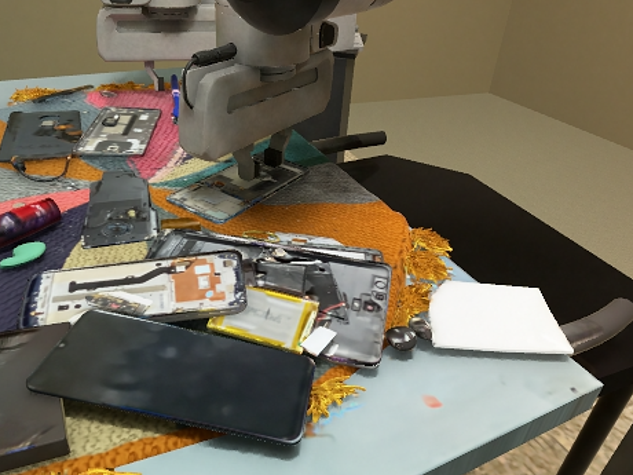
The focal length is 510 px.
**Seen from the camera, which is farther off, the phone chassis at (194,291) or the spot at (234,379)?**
The phone chassis at (194,291).

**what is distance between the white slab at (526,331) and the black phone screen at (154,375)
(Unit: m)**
0.258 metres.

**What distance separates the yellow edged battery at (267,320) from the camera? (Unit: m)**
0.355 metres.

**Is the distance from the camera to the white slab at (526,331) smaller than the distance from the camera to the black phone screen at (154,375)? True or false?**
False.

